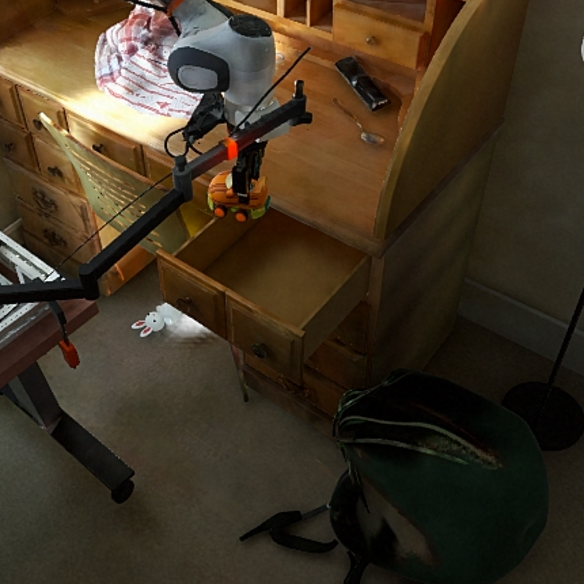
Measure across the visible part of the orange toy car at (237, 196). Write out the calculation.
True span ≈ 11.9 cm
Edge pixels: (208, 190), (269, 203)
Apparent span = sqrt((269 - 208)^2 + (203 - 190)^2) = 62 px
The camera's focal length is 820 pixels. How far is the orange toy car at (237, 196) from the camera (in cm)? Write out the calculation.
Distance = focal length * true span / apparent span = 820 * 11.9 / 62 = 157.4 cm
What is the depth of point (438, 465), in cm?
158.2
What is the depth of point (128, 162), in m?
1.929
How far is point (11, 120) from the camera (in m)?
2.210
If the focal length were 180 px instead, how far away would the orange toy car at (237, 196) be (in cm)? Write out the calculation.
Distance = focal length * true span / apparent span = 180 * 11.9 / 62 = 34.5 cm
